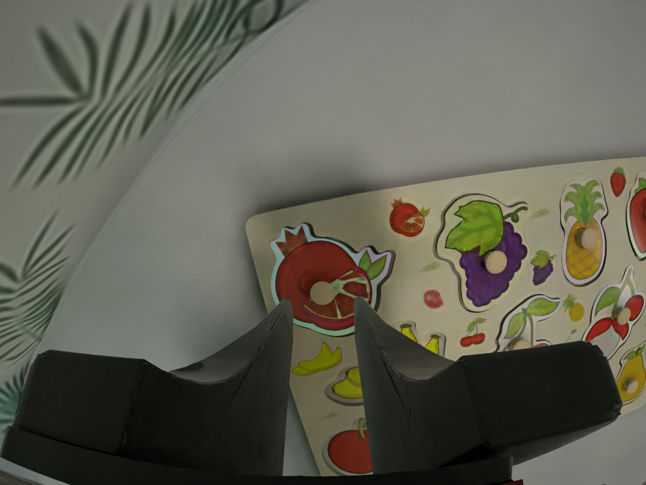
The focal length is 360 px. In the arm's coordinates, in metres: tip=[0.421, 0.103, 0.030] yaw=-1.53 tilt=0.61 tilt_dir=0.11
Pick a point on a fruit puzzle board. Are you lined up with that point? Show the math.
Fruit puzzle board: at (398, 215)
Spot straight below the gripper: (328, 262)
Offset right in the picture ≈ 0.038 m
Offset up in the picture ≈ 0.025 m
Picture right, in the arm's axes = (cos(yaw), sin(yaw)) = (cos(-1.53), sin(-1.53)) = (0.041, -0.999)
Picture up, in the arm's axes = (-sin(yaw), cos(yaw)) = (0.999, 0.041)
Move = offset right × picture right + offset up × picture up = 0.038 × (0.041, -0.999) + 0.025 × (0.999, 0.041) = (0.027, -0.037) m
Goal = tip + move = (0.421, 0.103) + (0.027, -0.037) = (0.448, 0.066) m
Distance to move = √(0.027² + (-0.037)²) = 0.046 m
Lined up (within 0.02 m)? 0.046 ≥ 0.02, so no
